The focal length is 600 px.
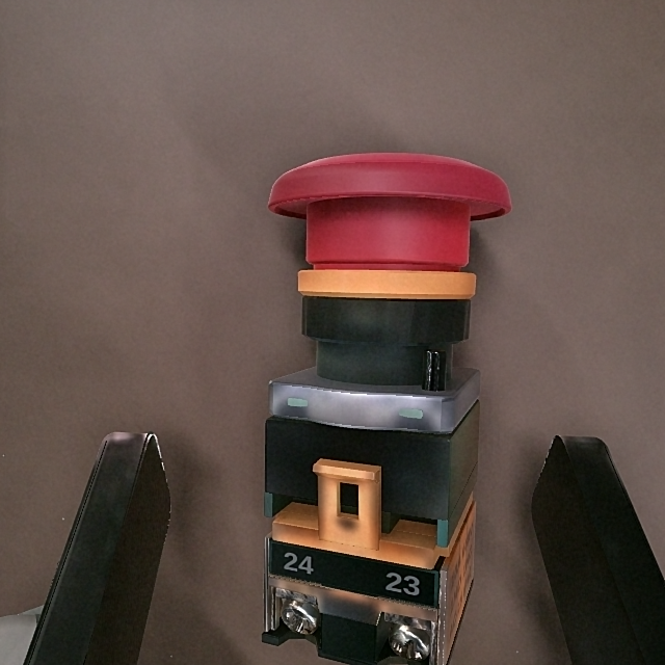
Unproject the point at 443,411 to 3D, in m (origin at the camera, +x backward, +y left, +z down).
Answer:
(-0.082, -0.015, 0.011)

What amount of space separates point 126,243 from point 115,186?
0.44 inches

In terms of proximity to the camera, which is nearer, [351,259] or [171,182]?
[351,259]

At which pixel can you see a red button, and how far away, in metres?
(383, 548), 0.086 metres

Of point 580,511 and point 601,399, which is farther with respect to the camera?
point 601,399

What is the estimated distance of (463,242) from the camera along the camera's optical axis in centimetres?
9.2

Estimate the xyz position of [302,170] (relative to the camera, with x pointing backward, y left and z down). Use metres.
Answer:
(-0.086, 0.004, -0.023)

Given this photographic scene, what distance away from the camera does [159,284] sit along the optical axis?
120 millimetres

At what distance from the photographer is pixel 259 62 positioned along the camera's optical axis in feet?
0.382

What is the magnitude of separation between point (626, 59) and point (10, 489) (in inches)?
5.87

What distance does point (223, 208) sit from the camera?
119 millimetres

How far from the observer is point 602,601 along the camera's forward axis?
7.9 centimetres

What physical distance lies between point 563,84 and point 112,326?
100 millimetres

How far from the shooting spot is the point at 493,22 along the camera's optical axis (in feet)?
0.379

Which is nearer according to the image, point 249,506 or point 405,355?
point 405,355

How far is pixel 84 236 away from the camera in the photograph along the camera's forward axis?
11.9 cm

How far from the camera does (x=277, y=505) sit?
0.094m

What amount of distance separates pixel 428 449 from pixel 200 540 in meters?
0.064
